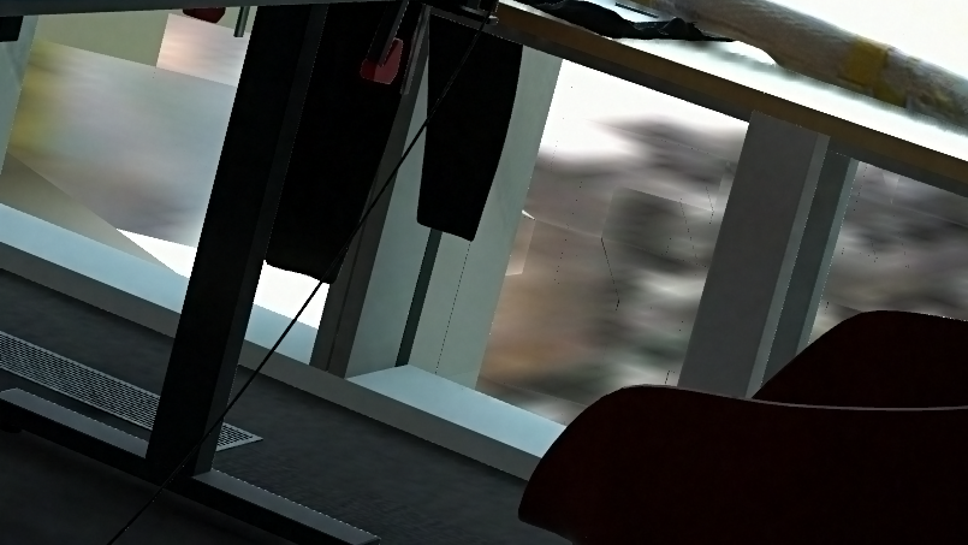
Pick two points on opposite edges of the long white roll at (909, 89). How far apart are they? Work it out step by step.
Physical size ≈ 7.0 cm
Edge pixels: (903, 108), (922, 57)
Apparent size = sqrt((922 - 903)^2 + (108 - 57)^2) = 54 px
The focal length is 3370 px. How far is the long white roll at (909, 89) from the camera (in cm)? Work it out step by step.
Distance = focal length * physical size / apparent size = 3370 * 7.0 / 54 = 436.9 cm
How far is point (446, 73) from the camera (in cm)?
488.8
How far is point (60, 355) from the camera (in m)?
4.915
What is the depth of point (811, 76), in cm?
438.9
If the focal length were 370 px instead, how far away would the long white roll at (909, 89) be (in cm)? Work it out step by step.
Distance = focal length * physical size / apparent size = 370 * 7.0 / 54 = 48.0 cm
